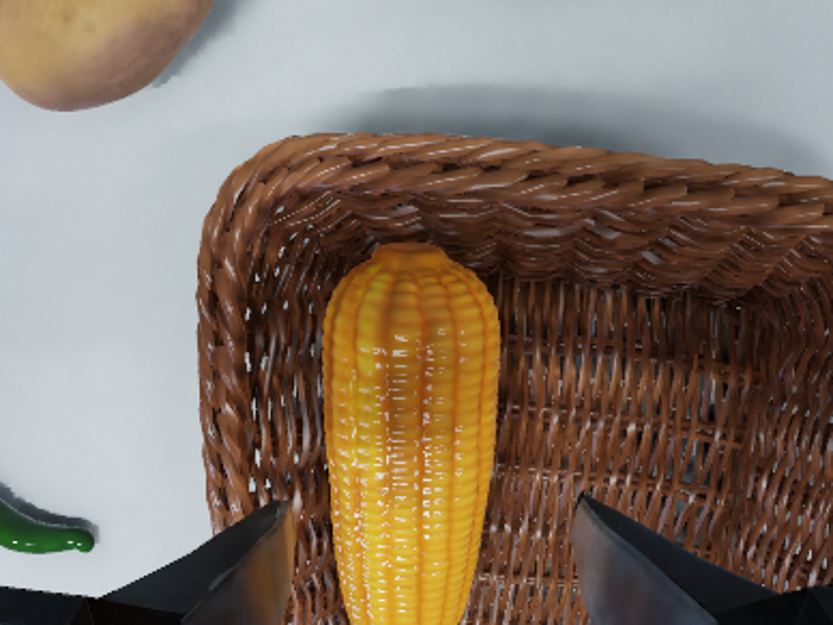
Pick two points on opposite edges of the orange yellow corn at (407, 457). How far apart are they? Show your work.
True span ~ 4.5 cm
Endpoints: (326, 457), (493, 457)
Apparent span = 493 - 326 = 167 px
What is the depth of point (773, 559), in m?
0.166
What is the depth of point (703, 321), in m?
0.179
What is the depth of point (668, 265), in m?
0.153
